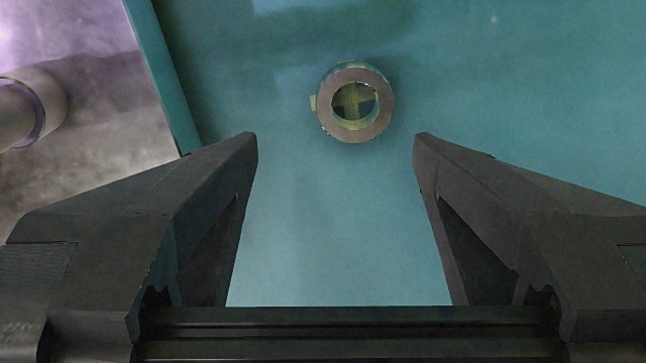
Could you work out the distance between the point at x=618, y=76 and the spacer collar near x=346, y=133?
Around 9.2 cm.
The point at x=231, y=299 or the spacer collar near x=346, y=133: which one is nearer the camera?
The spacer collar near x=346, y=133.
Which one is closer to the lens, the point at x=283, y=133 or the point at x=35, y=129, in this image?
The point at x=35, y=129.
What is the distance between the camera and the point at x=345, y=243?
Around 21.0 cm.
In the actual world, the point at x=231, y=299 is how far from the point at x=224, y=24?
Around 10.2 cm.
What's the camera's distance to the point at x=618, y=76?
Around 18.9 cm.
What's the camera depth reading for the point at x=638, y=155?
Around 19.9 cm.
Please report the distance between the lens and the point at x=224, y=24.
Around 18.0 cm.
